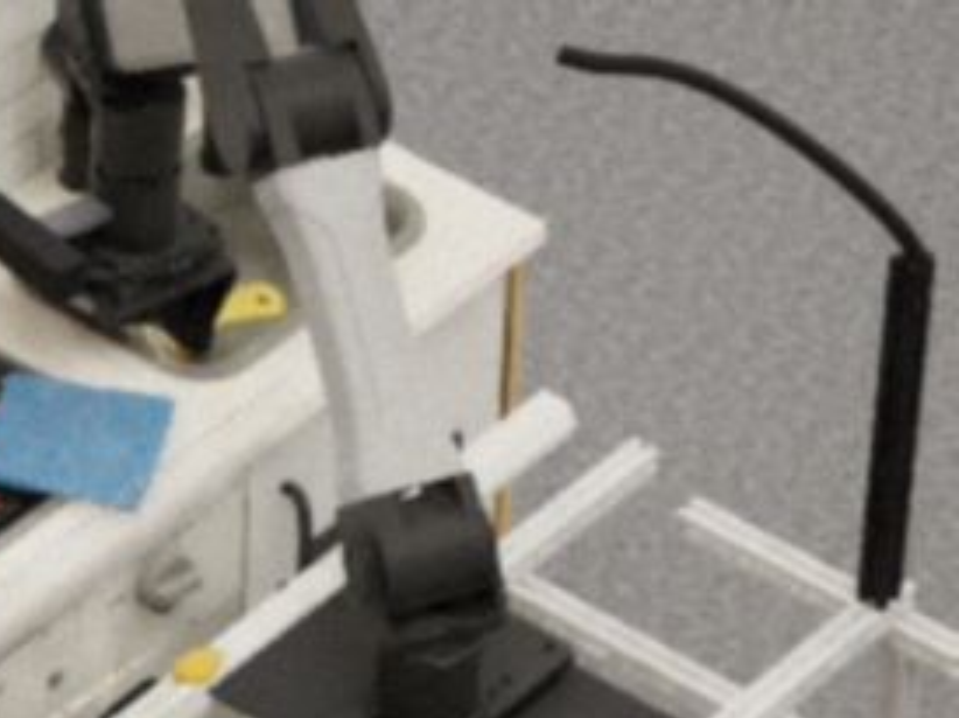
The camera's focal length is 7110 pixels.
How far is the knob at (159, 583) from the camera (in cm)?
452.5
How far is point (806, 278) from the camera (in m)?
5.545
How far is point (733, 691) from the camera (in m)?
4.217
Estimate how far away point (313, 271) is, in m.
4.068
